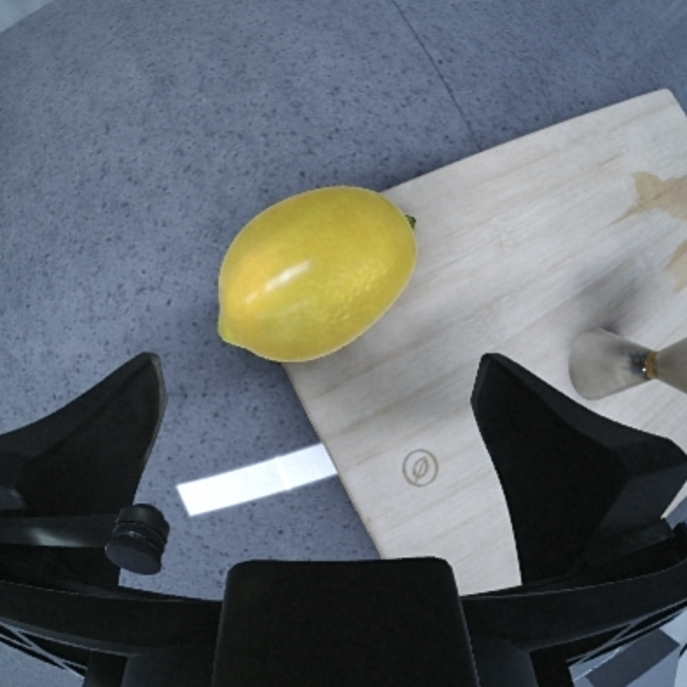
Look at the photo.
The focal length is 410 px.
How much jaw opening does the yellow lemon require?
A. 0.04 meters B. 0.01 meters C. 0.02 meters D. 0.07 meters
D
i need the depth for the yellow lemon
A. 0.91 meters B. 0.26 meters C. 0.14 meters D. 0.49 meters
C
